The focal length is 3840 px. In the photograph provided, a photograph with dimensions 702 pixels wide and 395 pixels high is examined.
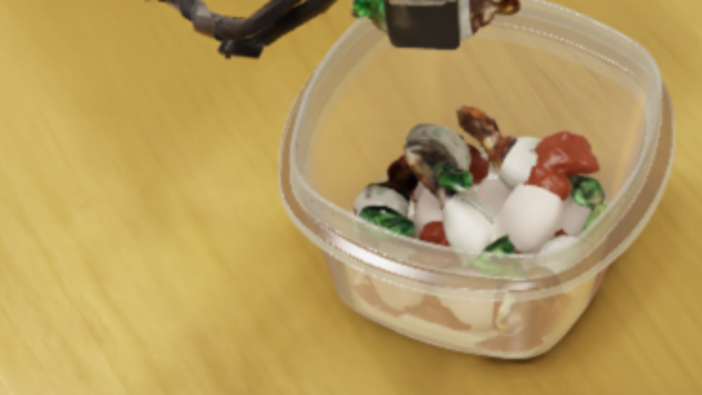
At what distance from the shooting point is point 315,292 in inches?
50.10

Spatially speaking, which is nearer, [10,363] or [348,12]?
[10,363]

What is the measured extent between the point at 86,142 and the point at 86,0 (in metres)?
0.068

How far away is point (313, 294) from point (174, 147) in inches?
3.25

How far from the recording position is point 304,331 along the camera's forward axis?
1.262 m

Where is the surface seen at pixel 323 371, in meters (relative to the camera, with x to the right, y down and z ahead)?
(-0.009, 0.057, 1.251)

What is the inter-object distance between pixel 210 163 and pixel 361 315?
86mm

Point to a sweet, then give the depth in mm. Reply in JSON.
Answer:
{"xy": [556, 155], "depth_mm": 1263}

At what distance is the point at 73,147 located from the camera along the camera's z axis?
1319 millimetres

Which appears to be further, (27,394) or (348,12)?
(348,12)

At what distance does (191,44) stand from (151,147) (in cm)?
5.0

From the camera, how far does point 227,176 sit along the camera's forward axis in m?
1.308

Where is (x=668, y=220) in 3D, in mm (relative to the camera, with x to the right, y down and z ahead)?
(107, 8, 1289)

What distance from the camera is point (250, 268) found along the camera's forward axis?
4.202 ft

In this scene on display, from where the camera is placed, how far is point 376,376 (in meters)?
1.248

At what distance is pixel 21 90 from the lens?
1.337 meters

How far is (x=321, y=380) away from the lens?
49.13 inches
